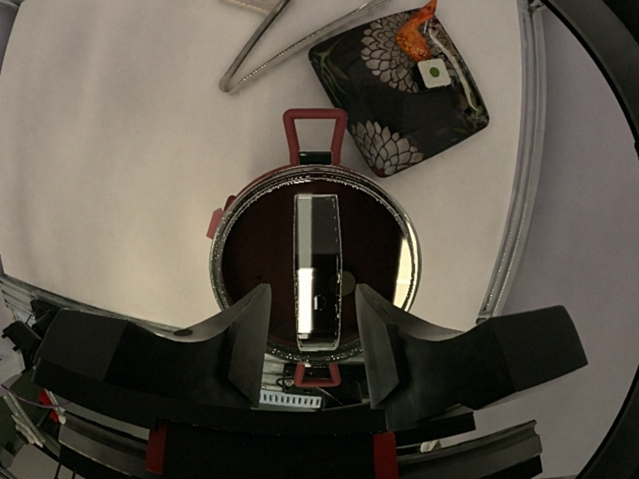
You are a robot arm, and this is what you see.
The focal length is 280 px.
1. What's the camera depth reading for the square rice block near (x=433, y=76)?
11.3 in, roughly.
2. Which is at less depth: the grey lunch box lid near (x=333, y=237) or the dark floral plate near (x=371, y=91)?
Closer: the grey lunch box lid
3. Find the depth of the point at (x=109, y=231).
I'd say 14.1 in.
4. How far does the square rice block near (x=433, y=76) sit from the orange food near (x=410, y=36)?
Roughly 2.5 in in a straight line.
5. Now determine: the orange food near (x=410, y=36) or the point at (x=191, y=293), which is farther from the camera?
That would be the point at (x=191, y=293).
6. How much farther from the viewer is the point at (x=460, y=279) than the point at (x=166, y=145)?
By about 2.8 in.
